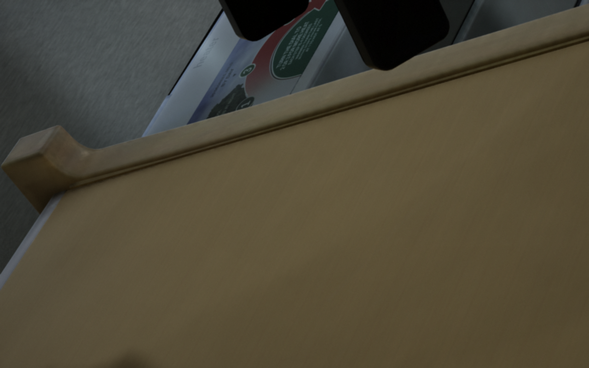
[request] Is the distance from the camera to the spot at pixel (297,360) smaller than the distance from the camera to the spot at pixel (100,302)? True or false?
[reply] True
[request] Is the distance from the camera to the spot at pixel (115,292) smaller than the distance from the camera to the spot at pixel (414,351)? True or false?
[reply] False
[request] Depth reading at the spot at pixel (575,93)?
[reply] Roughly 26.8 in
